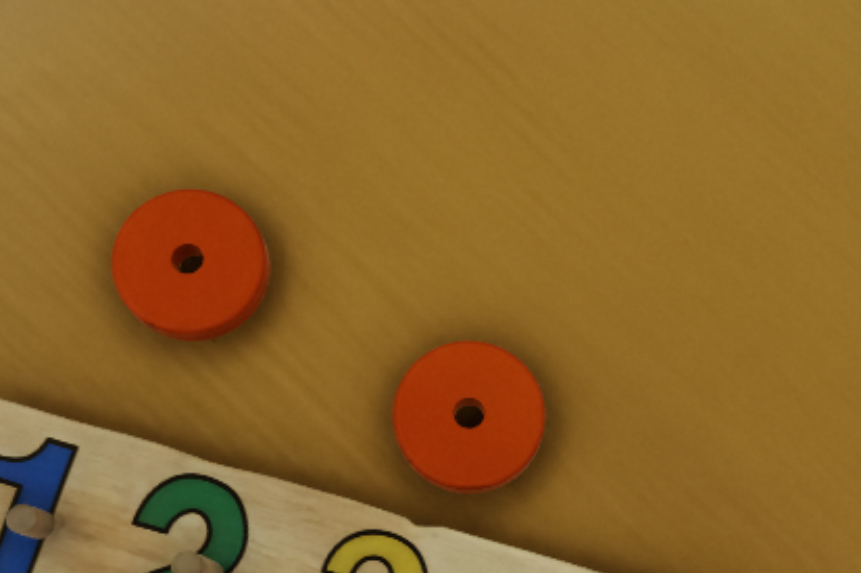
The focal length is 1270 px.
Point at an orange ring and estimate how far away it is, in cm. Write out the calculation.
Position in the image: (207, 288)
Edge pixels: (135, 208), (247, 320)
Size in the image = √((247 - 135)² + (320 - 208)²) = 158 px
Real size ≈ 3.8 cm
Depth = focal length · real size / size in the image = 1270 · 3.8 / 158 = 30.5 cm
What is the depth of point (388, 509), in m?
0.316
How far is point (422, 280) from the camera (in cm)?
32.7
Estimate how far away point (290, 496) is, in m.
0.302
